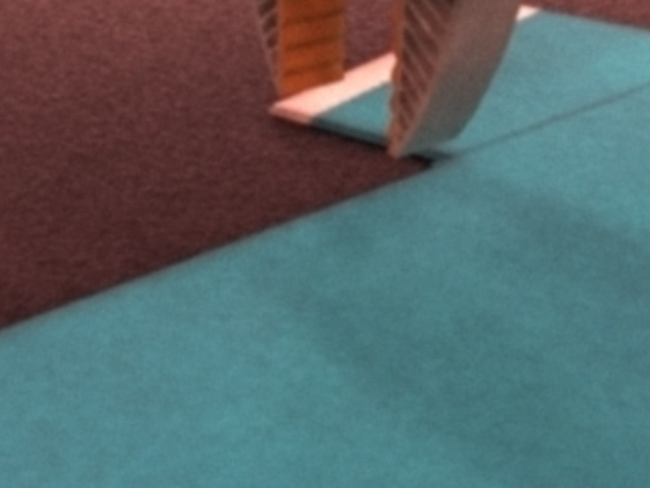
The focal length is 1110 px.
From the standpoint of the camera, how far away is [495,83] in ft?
0.96

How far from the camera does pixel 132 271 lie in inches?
8.54

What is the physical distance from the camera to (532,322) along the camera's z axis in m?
0.19

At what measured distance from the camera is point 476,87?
197mm

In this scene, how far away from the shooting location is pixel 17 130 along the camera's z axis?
0.898ft

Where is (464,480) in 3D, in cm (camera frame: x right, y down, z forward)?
(2.0, 3.4, 15.9)

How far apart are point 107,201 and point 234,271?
0.152 ft

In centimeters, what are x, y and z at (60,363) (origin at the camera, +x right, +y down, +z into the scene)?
(-4.3, 1.9, 18.4)

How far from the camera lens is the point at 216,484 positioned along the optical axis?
0.521 ft

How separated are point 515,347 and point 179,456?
60 millimetres

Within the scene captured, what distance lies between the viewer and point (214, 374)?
0.18m

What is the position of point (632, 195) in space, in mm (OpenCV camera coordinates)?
(66, -10, 236)

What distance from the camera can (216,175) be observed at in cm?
25.3

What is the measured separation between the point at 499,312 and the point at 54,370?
0.249 feet

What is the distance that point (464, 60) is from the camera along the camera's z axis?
18.7 cm
